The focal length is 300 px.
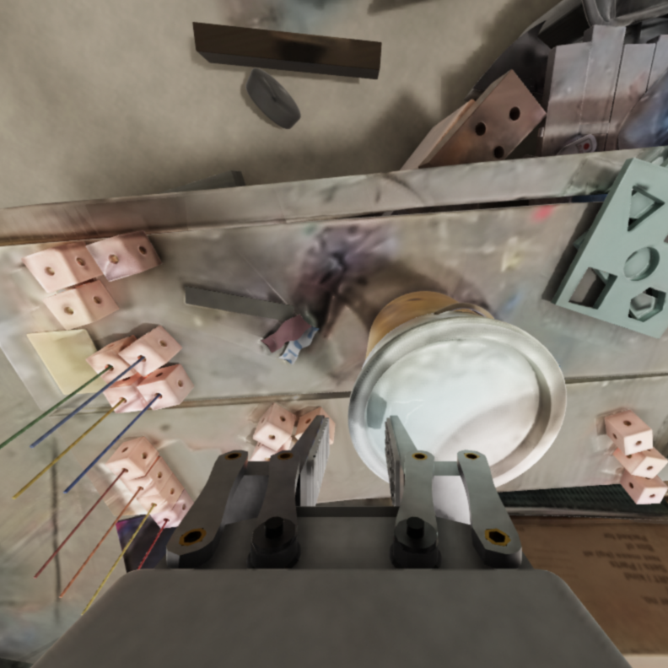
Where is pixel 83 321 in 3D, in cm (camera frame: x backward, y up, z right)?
(-28.2, 1.0, -20.5)

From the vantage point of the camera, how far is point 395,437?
14.6 cm

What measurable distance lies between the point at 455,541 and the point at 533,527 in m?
1.011

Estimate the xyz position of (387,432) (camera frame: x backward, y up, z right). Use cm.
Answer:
(-15.9, -5.2, 3.1)

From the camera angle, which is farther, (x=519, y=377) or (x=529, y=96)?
(x=529, y=96)

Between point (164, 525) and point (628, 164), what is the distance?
580 mm

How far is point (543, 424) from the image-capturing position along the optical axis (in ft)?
0.579

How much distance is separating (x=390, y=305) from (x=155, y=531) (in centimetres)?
59.7

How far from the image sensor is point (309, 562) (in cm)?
7.5

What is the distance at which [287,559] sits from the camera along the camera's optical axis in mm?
74

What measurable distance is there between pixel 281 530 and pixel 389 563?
2.7cm

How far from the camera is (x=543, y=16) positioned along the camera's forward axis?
58.2cm

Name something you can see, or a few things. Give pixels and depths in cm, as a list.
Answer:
- wooden board (480, 125): 45.9 cm
- grey blade (217, 303): 29.5 cm
- crumpled scrap (298, 336): 29.1 cm

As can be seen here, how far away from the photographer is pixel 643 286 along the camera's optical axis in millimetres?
236

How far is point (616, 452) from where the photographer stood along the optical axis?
335 millimetres

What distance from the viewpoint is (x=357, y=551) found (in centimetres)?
7.7

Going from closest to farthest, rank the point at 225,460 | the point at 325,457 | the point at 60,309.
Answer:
the point at 225,460, the point at 325,457, the point at 60,309

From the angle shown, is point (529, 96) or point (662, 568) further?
point (662, 568)
